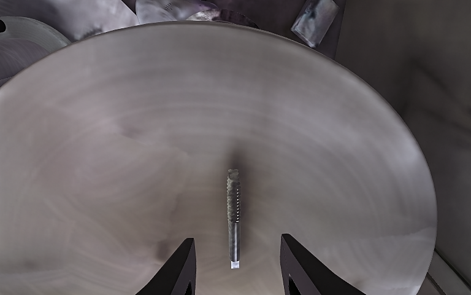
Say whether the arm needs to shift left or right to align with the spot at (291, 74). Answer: right
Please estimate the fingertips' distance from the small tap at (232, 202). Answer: 18 mm
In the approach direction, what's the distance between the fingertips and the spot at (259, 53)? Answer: 18 mm
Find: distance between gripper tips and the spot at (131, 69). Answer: 77 mm
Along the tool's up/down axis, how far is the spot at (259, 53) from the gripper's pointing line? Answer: 70 mm up
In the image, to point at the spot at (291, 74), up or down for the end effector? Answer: up
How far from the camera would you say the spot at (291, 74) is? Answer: 99 mm
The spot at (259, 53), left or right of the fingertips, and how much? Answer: 8 mm to the right
